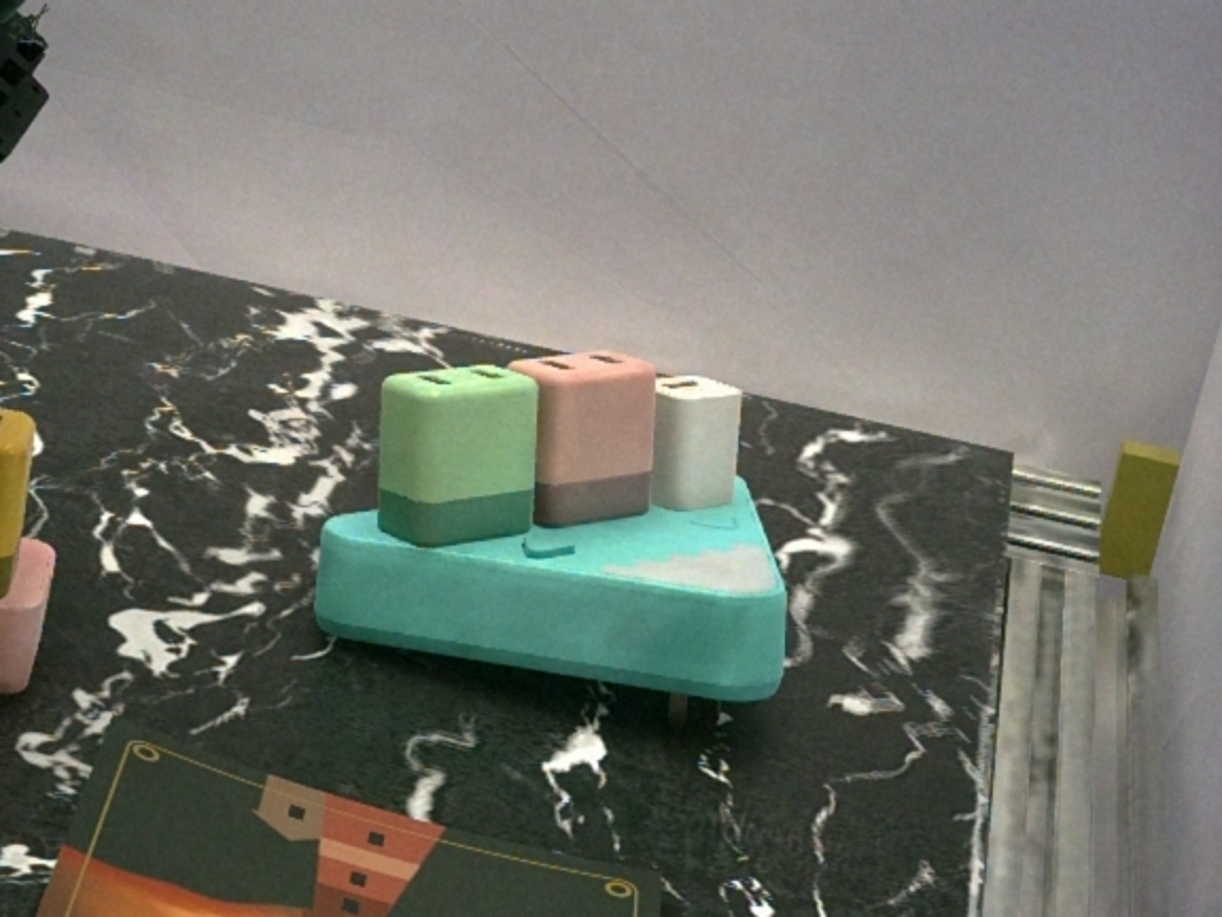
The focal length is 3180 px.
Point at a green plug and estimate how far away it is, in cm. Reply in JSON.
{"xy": [484, 485], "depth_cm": 89.6}
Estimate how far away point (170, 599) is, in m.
0.92
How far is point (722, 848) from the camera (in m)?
0.84
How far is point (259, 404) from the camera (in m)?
1.06
